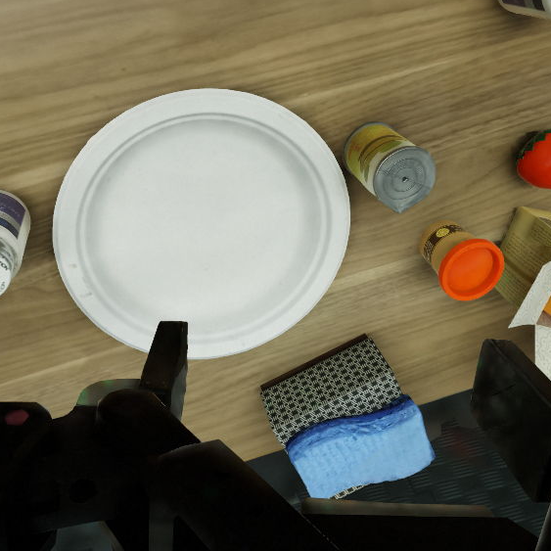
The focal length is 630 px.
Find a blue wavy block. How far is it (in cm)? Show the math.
Location: (352, 460)
Edges: (296, 470), (424, 429)
Size in pixels = sqrt((424 - 296)**2 + (470 - 429)**2) = 134 px
Physical size ~ 10.8 cm
Depth = focal length * physical size / size in pixels = 630 * 10.8 / 134 = 50.8 cm
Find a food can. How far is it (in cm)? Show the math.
Location: (391, 159)
Edges: (367, 188), (409, 142)
Size in pixels = sqrt((409 - 367)**2 + (188 - 142)**2) = 62 px
Physical size ~ 4.1 cm
Depth = focal length * physical size / size in pixels = 630 * 4.1 / 62 = 41.7 cm
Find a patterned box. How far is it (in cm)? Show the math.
Location: (367, 389)
Edges: (270, 425), (389, 365)
Size in pixels = sqrt((389 - 270)**2 + (425 - 365)**2) = 133 px
Physical size ~ 10.9 cm
Depth = focal length * physical size / size in pixels = 630 * 10.9 / 133 = 51.6 cm
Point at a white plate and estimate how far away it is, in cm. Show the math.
Location: (243, 199)
Edges: (53, 223), (350, 223)
Size in pixels = 350 - 53 = 297 px
Physical size ~ 21.6 cm
Depth = focal length * physical size / size in pixels = 630 * 21.6 / 297 = 45.8 cm
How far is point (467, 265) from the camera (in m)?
0.481
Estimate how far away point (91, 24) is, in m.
0.398
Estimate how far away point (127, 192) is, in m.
0.453
